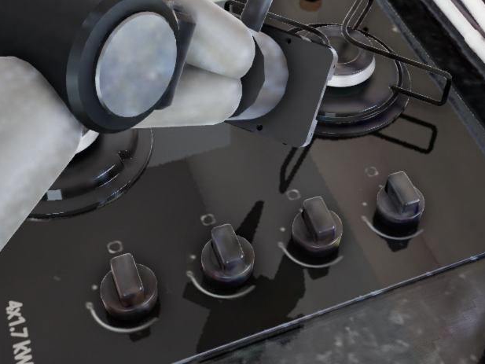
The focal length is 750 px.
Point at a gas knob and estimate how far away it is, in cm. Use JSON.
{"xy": [122, 301], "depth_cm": 49.5}
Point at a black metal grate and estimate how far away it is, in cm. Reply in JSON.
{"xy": [396, 90], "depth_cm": 67.4}
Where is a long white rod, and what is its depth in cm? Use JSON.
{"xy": [479, 49], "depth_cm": 74.2}
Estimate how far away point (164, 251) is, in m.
0.551
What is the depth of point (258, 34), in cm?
44.5
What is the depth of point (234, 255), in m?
0.517
